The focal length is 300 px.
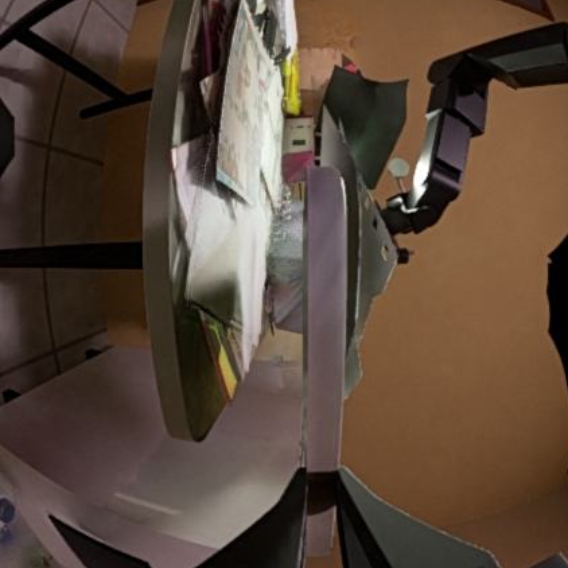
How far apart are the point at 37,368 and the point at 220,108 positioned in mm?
1015

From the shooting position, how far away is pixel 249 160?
0.894ft

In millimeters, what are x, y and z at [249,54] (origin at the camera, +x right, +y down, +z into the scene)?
(-36, -218, 227)

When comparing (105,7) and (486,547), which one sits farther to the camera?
(486,547)

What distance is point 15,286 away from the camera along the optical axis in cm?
65.7

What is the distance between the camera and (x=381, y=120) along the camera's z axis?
0.621 m

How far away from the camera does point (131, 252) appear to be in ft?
0.973

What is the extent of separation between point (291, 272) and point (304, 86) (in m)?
0.543

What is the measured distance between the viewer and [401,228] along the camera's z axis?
511 mm

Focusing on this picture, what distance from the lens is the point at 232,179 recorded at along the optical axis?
21.8cm

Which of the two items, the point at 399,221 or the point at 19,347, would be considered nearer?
the point at 399,221

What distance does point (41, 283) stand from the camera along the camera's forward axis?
0.766 m

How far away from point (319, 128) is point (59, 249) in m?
0.624

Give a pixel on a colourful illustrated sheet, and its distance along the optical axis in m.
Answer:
[240,133], 0.230 m

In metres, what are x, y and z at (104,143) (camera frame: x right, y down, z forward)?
(-0.763, -0.572, 1.008)

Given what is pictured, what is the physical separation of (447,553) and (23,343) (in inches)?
42.21

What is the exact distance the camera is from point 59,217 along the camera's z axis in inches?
32.82

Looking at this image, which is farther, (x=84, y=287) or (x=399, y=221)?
(x=84, y=287)
